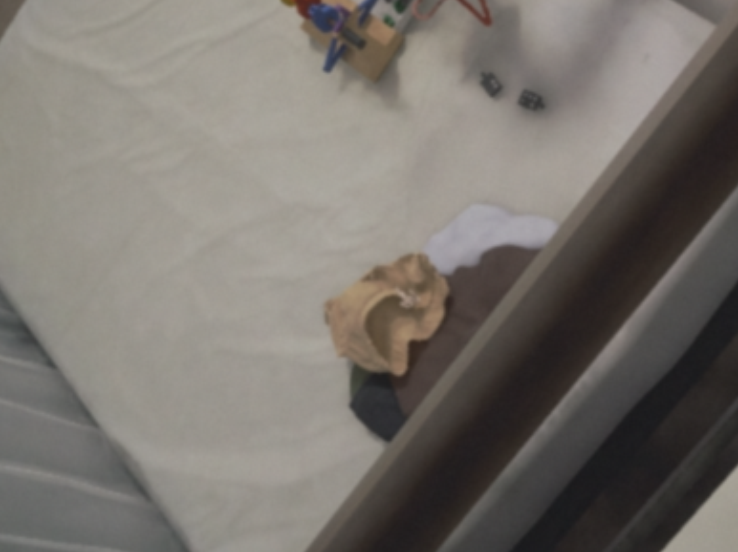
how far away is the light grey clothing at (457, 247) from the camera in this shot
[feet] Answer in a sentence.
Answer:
The light grey clothing at (457, 247) has a depth from the camera of 8.1 feet.
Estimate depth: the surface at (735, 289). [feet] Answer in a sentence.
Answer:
The camera is separated from the surface at (735, 289) by 7.8 feet.
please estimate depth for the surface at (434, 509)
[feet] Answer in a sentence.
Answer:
The camera sees the surface at (434, 509) at a depth of 7.0 feet.
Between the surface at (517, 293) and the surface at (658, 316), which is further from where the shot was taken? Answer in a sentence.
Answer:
Of the surface at (658, 316) and the surface at (517, 293), the one farther from the camera is the surface at (658, 316).
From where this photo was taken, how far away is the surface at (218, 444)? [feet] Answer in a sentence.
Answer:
The distance between the lens and the surface at (218, 444) is 9.0 feet.
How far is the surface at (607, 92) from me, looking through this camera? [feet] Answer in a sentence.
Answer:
Along the camera's viewing axis, the surface at (607, 92) is 7.9 feet out.
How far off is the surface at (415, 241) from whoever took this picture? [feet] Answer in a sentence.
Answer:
The distance from the camera to the surface at (415, 241) is 8.4 feet.
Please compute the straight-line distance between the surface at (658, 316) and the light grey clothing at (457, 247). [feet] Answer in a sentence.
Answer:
Measured point to point, the surface at (658, 316) and the light grey clothing at (457, 247) are 1.3 feet apart.
